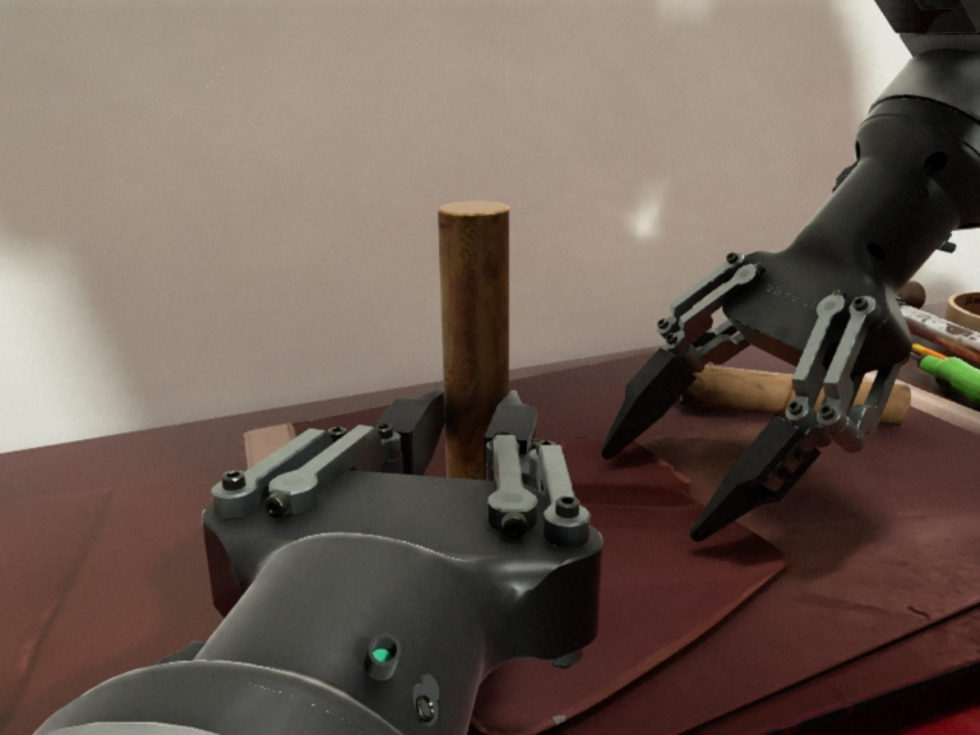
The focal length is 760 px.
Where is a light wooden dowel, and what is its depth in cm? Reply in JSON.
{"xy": [488, 297], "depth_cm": 24.7}
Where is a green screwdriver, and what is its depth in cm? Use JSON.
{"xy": [960, 382], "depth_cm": 46.1}
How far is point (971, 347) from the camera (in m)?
0.506
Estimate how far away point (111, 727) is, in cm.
8.4
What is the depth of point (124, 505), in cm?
36.6
